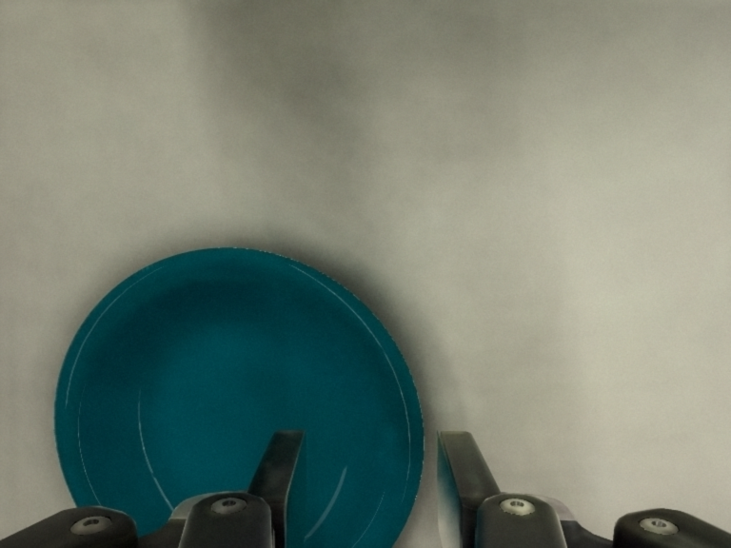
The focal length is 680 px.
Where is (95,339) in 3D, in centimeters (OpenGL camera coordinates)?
(-7.0, -1.7, -17.8)

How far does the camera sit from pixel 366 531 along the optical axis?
0.557 ft

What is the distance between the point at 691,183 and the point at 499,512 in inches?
3.79

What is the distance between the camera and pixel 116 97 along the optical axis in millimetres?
186

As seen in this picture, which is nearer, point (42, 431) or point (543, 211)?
point (543, 211)

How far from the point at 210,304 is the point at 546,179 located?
90 mm

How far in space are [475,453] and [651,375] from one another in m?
0.058

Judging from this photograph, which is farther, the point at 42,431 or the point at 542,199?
the point at 42,431

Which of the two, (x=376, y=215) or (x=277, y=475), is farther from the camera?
(x=376, y=215)

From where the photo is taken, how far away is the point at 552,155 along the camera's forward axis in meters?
0.161

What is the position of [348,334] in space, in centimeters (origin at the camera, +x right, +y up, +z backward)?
(-0.4, -1.5, -16.6)

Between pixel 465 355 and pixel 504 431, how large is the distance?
0.021 meters

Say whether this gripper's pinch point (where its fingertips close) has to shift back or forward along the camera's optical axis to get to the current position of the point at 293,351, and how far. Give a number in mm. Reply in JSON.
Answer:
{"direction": "forward", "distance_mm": 33}

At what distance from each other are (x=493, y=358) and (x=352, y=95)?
2.93 inches

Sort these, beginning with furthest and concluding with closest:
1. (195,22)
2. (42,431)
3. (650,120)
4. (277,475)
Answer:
1. (42,431)
2. (195,22)
3. (650,120)
4. (277,475)

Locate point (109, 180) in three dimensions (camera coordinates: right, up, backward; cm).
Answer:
(-7.1, 2.6, -18.9)

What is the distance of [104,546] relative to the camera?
0.294 feet

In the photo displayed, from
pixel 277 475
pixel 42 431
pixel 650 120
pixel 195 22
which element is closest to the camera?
pixel 277 475

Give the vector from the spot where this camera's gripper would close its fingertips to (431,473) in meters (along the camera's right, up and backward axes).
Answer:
(0.016, -0.009, -0.030)

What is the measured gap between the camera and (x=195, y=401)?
187 mm

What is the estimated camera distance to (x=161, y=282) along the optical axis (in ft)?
0.567

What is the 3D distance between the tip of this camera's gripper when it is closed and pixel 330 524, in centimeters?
4.1

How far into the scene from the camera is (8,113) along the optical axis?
0.194 metres

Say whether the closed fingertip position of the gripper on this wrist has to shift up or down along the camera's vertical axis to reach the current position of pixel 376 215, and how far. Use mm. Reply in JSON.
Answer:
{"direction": "up", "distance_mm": 58}

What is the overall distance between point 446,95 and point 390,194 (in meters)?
0.028

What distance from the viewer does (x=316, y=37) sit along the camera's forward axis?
6.75 inches

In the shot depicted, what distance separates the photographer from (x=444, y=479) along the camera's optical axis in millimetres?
131
